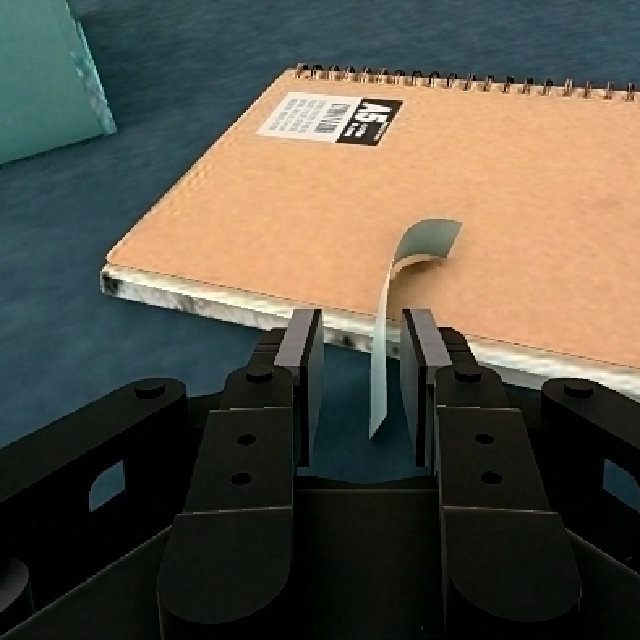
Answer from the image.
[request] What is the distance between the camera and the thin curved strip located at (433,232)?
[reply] 7.5 inches.
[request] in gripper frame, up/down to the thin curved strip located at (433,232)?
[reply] Up: 0.8 inches.
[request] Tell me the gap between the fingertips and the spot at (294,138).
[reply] 5.4 inches.
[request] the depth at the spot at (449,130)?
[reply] 10.1 inches.
